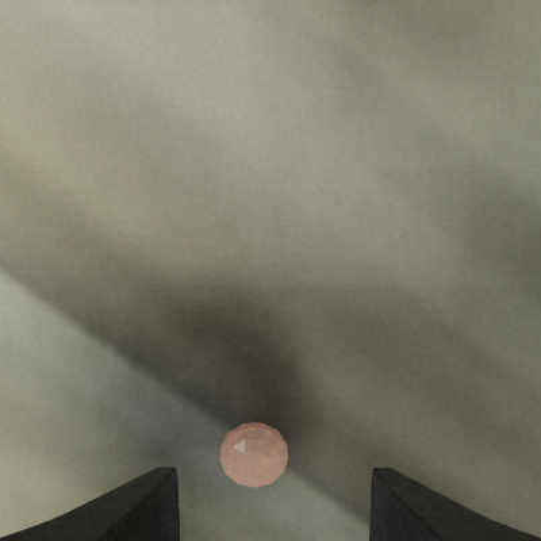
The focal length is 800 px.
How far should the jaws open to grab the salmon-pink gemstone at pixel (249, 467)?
11 mm
